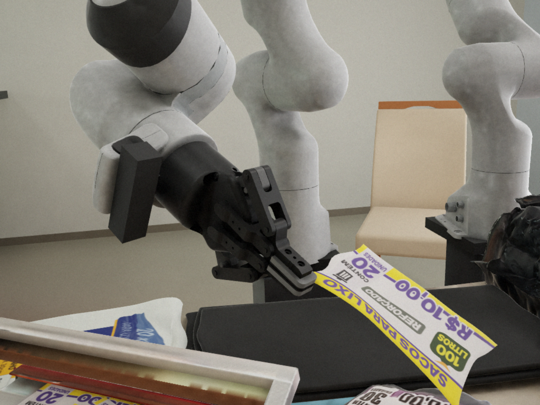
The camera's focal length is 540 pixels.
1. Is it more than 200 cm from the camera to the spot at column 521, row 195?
No.
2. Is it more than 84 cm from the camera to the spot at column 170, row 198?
No.
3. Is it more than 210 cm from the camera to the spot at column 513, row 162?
No.
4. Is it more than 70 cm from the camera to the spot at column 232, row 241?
No.
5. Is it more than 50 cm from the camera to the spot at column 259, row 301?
Yes.
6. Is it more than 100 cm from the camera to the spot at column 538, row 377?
No.
